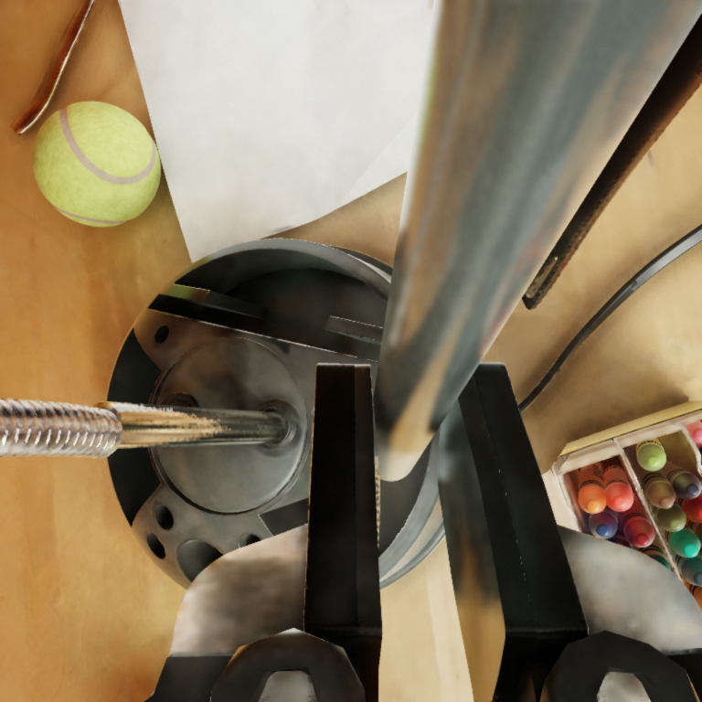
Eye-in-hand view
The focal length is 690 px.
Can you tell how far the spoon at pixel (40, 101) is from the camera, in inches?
The depth is 16.1 in.
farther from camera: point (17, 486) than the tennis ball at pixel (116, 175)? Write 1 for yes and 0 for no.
1
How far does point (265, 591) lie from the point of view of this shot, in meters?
Depth: 0.064 m.
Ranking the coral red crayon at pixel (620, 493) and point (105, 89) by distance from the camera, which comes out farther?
That would be point (105, 89).
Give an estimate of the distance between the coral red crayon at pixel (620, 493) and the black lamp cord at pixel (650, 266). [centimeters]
The distance is about 13.6 cm.
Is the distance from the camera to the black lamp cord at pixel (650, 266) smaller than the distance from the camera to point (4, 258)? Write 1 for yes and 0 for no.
1
